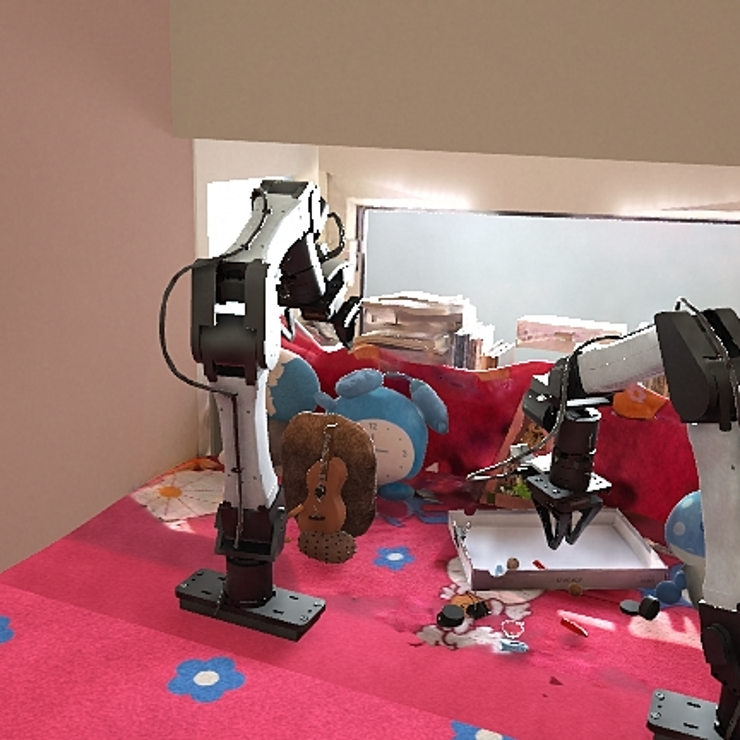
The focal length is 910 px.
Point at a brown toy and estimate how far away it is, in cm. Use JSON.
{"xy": [324, 458], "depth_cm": 135.9}
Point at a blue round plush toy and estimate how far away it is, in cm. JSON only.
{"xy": [398, 447], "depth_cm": 155.4}
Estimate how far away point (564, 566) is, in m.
1.373
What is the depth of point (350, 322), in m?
1.363
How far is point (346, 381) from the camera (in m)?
1.565
